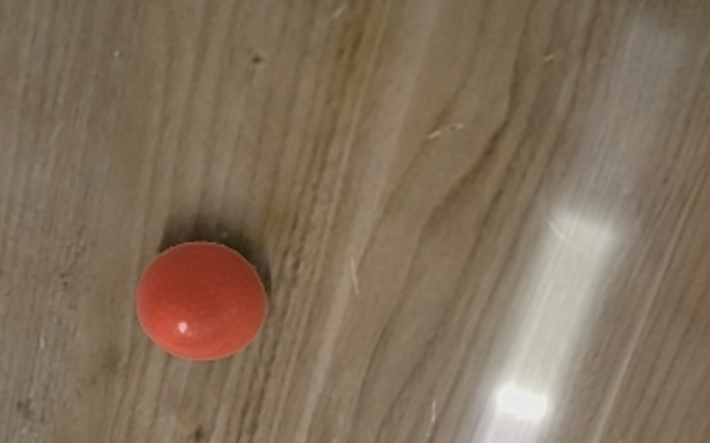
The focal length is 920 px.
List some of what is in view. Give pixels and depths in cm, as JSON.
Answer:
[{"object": "small red strawberry", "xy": [191, 321], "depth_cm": 30.5}]

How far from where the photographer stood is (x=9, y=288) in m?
0.367

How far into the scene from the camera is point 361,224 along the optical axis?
1.105ft

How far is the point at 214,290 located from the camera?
0.313 m

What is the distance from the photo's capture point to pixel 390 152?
1.083 ft

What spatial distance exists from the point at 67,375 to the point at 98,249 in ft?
0.171

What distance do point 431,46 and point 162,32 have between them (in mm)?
92

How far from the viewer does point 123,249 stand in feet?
1.166

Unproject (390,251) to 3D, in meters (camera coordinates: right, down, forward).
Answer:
(0.013, 0.011, 0.337)

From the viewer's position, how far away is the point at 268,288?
34.8cm

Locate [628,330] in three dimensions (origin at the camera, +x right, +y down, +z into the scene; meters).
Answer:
(0.100, 0.040, 0.325)

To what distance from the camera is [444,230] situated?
0.332 meters

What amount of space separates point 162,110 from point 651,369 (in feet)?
0.652

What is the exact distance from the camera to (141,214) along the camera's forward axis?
0.352m
